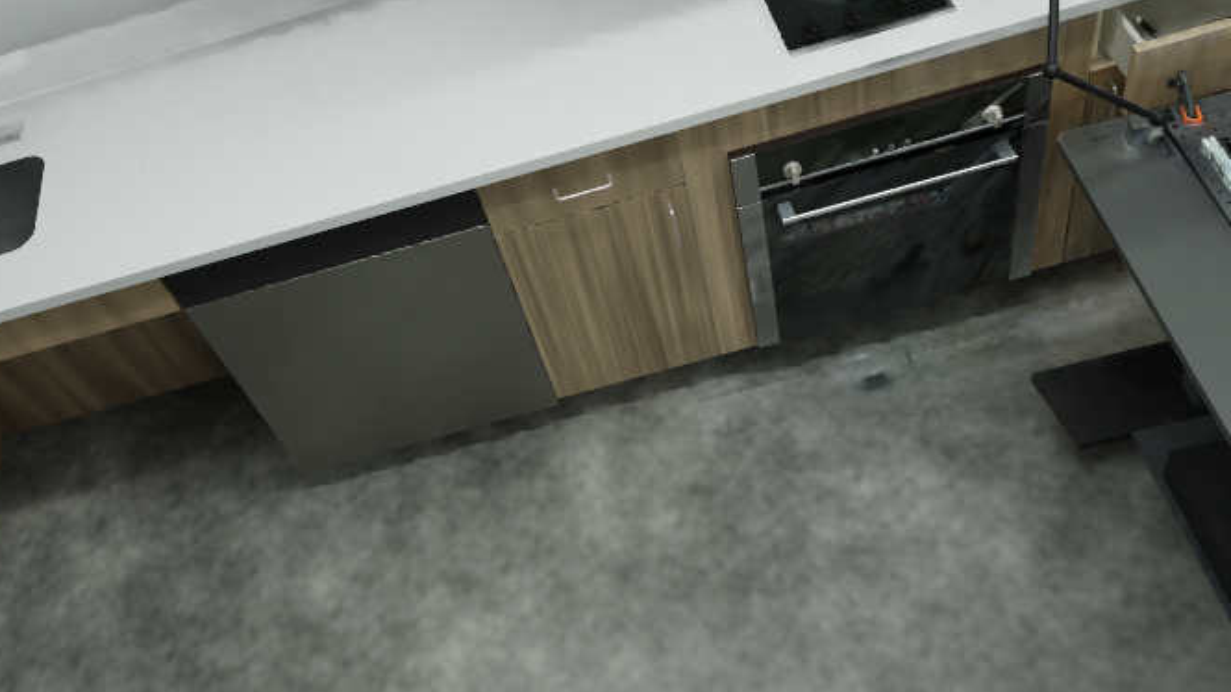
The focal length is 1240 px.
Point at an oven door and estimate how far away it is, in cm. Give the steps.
Pixel: (919, 202)
Edge pixels: (746, 275), (1039, 196)
Size in pixels = sqrt((1039 - 746)^2 + (275 - 196)^2) = 303 px
True size: about 59.9 cm
Depth = focal length * true size / size in pixels = 1240 * 59.9 / 303 = 245.1 cm
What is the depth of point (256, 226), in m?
2.232
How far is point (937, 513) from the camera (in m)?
2.504
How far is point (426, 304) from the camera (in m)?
2.452
